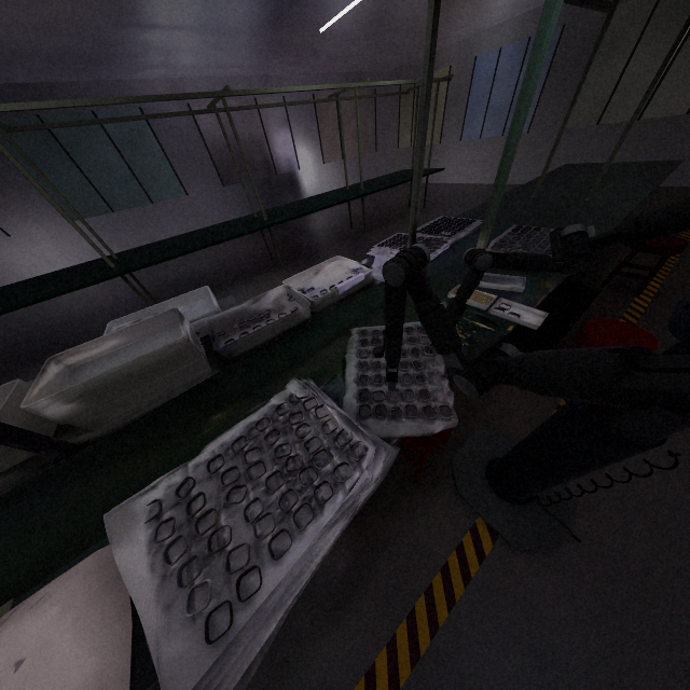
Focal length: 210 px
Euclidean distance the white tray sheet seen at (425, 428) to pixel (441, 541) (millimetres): 797
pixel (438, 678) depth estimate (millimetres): 761
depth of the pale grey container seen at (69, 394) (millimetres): 712
